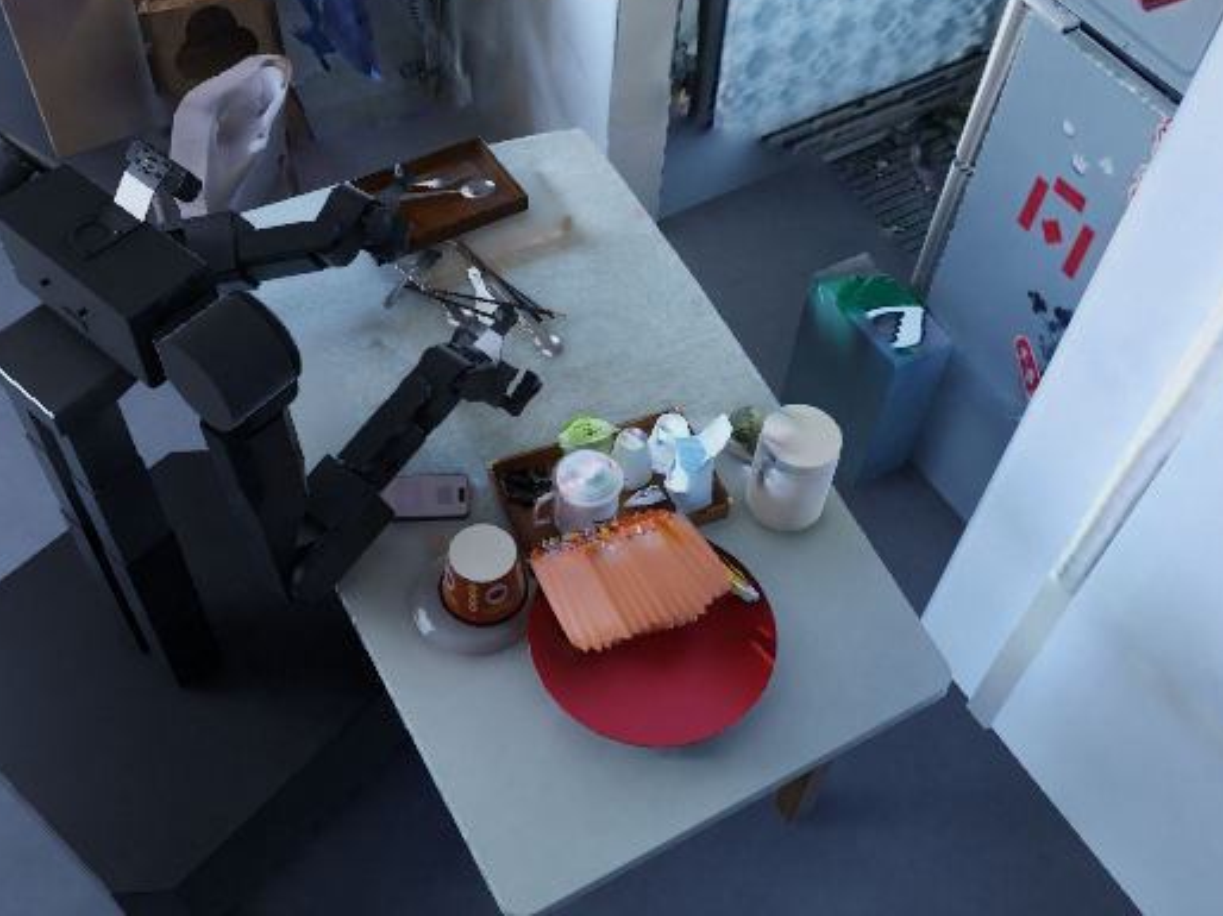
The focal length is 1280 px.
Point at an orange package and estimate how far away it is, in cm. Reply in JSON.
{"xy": [655, 572], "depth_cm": 153.6}
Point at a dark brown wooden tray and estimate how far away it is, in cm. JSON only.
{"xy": [424, 212], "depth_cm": 216.1}
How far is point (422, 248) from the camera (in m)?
2.110
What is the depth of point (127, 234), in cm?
142.5
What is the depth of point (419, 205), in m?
2.171
